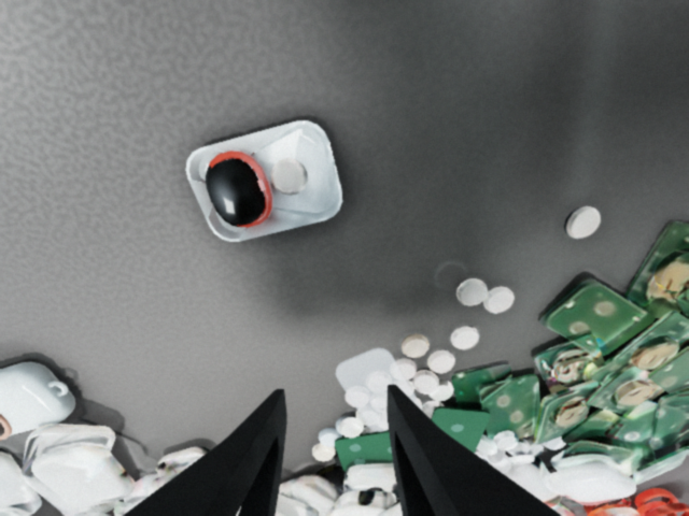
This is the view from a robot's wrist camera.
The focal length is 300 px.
What is the two-direction offset between the gripper axis and pixel column 589, row 497? Roughly is fine.
Shift 6 inches right and 4 inches down.
Calculate the tool-frame translation, excluding approach, that aligns the gripper with pixel column 686, row 235. Roughly is fine.
You'd go 6 inches right and 2 inches up.
Are the gripper fingertips closer than 1.7 inches to pixel column 421, row 340? Answer yes or no.
no
